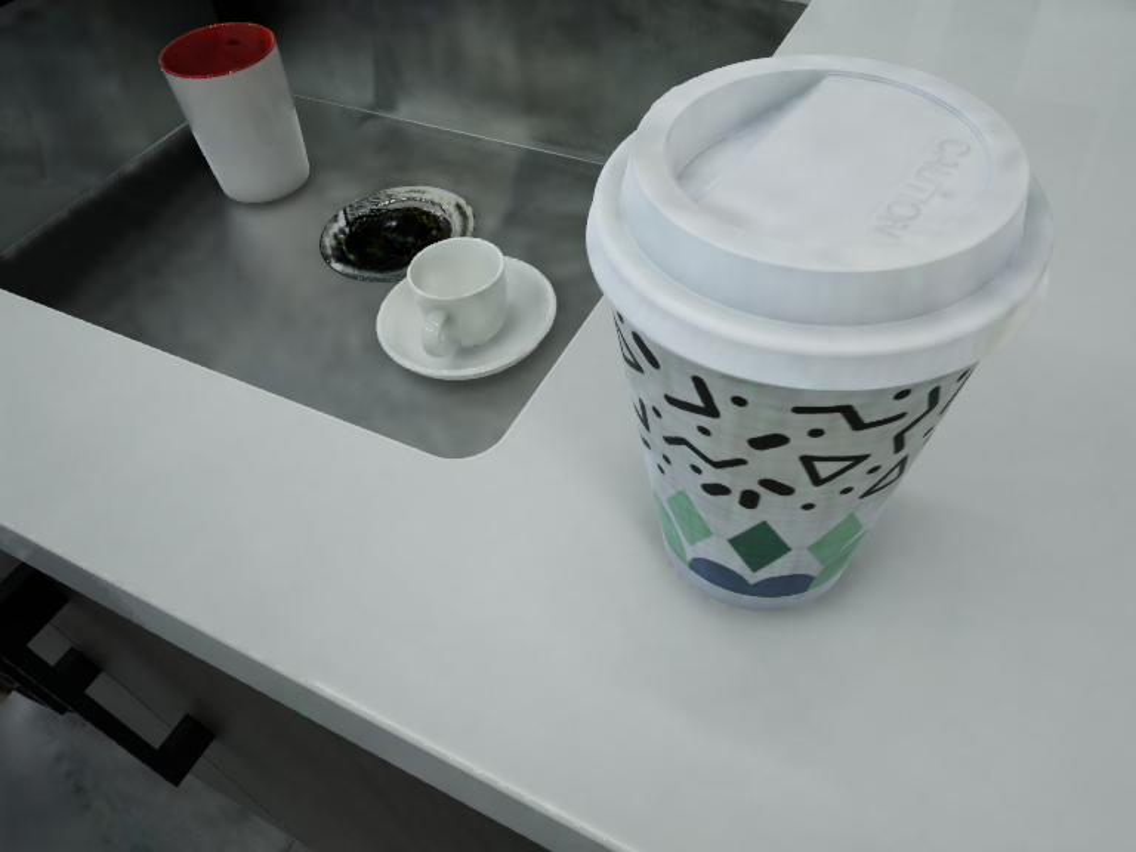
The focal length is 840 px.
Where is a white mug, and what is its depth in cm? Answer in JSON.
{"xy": [235, 98], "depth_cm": 62.1}
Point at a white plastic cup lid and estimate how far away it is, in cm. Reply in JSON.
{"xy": [784, 275], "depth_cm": 14.0}
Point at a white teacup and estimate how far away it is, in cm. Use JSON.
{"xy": [450, 284], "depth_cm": 57.3}
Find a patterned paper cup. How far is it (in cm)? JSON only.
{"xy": [784, 500], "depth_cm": 18.5}
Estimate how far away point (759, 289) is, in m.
0.143
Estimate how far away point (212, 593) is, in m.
0.258
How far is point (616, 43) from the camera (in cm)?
61.0
